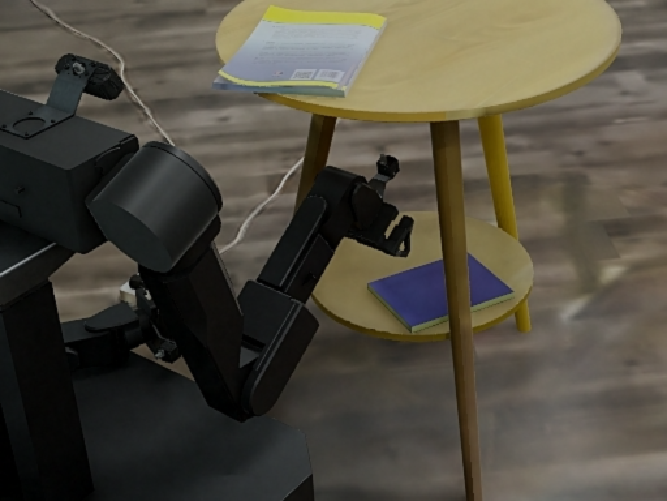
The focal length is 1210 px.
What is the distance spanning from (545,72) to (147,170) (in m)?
0.597

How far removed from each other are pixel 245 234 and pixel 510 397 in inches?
31.50

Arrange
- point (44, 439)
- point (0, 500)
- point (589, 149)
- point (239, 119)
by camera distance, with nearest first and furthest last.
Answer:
1. point (44, 439)
2. point (0, 500)
3. point (589, 149)
4. point (239, 119)

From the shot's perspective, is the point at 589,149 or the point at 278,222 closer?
the point at 278,222

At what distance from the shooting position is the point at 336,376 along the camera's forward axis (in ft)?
7.508

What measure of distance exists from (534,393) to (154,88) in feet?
5.436

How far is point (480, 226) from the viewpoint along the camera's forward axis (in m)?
2.185

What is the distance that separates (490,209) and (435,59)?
1081 mm

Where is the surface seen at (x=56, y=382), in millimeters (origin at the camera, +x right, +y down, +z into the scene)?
(-359, 172, 1573)

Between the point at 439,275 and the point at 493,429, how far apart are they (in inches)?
12.25

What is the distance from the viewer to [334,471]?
207.0 cm

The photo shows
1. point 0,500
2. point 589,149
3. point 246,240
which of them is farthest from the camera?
point 589,149

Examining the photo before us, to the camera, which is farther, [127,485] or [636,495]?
[636,495]

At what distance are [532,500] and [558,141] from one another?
1.267 m

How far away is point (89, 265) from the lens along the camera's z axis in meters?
2.661

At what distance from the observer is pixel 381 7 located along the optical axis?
6.270 feet

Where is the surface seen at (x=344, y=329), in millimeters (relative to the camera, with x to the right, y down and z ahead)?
(22, 157, 2413)

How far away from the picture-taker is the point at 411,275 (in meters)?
2.036

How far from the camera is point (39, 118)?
1.518 meters

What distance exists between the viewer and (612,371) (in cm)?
225.8

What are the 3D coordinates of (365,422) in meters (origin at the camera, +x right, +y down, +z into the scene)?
(0.057, 0.307, 2.174)

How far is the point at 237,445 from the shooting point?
69.46 inches
